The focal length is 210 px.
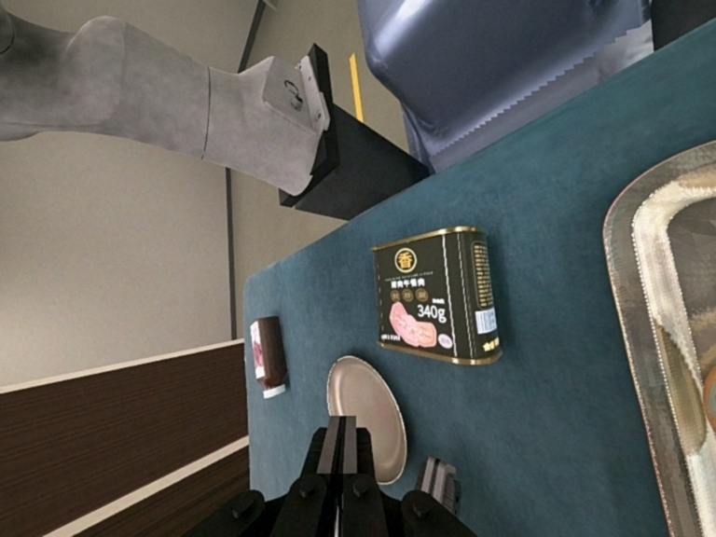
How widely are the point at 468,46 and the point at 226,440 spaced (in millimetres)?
1442

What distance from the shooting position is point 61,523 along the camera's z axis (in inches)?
25.26

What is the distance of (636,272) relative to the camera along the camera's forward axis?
107 mm

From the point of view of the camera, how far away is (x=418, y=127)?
0.36 m

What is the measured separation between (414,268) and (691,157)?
0.453 feet

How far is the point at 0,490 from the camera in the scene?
62.8 centimetres

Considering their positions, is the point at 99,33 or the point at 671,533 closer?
the point at 671,533

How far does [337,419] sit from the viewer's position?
10.5 cm

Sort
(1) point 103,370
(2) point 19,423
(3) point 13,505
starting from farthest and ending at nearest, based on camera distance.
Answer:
1. (1) point 103,370
2. (2) point 19,423
3. (3) point 13,505

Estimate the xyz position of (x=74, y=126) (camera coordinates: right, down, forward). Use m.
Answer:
(-0.295, -0.148, 0.216)

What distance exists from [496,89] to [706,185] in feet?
0.91

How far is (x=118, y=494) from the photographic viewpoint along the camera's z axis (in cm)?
72.2

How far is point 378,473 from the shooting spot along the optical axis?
0.800ft

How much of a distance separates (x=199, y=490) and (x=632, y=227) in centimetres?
131.3

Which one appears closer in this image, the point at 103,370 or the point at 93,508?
the point at 93,508

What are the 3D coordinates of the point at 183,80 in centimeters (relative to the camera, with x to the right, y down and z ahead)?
(-18.8, -20.2, 22.4)

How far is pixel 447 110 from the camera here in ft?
1.01
